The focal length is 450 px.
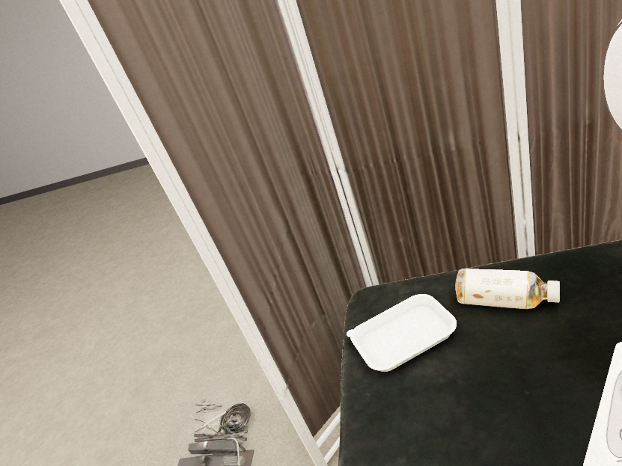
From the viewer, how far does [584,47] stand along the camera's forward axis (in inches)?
45.46

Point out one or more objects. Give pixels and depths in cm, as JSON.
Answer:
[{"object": "drink bottle", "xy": [507, 289], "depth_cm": 82.8}, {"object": "white rectangular tray", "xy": [396, 347], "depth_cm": 86.9}]

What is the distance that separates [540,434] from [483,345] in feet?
0.60

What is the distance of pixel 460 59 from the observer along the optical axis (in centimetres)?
115.9

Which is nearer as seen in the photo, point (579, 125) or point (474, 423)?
point (474, 423)

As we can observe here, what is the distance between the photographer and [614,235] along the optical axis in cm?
147.8

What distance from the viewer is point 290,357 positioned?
129.7 centimetres

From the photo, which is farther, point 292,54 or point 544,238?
point 544,238

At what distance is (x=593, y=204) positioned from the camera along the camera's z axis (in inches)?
55.45

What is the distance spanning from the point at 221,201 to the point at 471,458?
714 mm

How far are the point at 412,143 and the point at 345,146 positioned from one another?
0.19 metres

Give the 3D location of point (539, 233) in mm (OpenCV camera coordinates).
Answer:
(758, 2, 1460)

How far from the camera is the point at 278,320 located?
123.6cm

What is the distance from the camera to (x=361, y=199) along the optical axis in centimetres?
136.4

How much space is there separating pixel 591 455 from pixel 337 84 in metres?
0.96

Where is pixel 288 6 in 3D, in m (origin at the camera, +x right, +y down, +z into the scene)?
(-0.054, -0.545, 1.070)

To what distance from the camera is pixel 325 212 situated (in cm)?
130.3

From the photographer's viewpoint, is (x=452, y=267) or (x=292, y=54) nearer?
(x=292, y=54)
